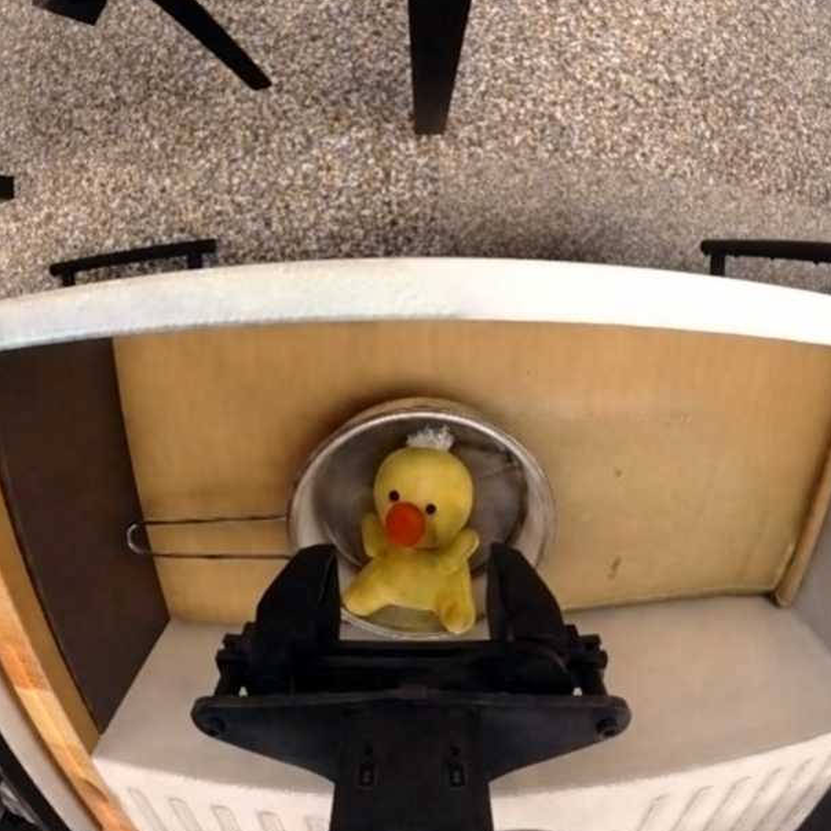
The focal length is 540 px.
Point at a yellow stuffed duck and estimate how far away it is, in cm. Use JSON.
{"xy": [431, 493], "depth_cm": 18.1}
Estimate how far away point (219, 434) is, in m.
0.203
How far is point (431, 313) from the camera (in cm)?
11.1
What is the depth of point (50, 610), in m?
0.144
